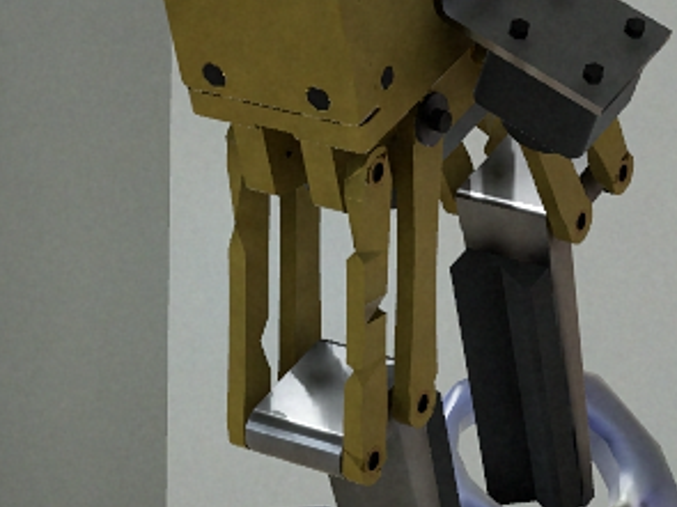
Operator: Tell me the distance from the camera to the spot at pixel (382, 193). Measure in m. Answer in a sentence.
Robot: Measured from the camera, the spot at pixel (382, 193) is 0.548 metres away.
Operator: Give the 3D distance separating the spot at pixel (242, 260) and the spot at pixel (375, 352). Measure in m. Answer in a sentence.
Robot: The 3D distance between the spot at pixel (242, 260) and the spot at pixel (375, 352) comes to 0.031 metres.
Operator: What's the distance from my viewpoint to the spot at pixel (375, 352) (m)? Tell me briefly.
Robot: The depth of the spot at pixel (375, 352) is 0.559 metres.
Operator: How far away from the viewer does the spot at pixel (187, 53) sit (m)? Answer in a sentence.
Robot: The distance between the lens and the spot at pixel (187, 53) is 0.543 metres.
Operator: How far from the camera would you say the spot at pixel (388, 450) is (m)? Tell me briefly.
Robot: The spot at pixel (388, 450) sits 0.589 metres from the camera.
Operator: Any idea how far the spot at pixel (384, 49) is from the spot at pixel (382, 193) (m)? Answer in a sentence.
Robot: Taking depth into account, the spot at pixel (384, 49) and the spot at pixel (382, 193) are 0.032 metres apart.
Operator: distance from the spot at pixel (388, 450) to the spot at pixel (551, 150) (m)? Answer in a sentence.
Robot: The vector from the spot at pixel (388, 450) to the spot at pixel (551, 150) has a length of 0.077 metres.
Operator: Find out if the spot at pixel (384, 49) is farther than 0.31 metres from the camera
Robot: Yes.
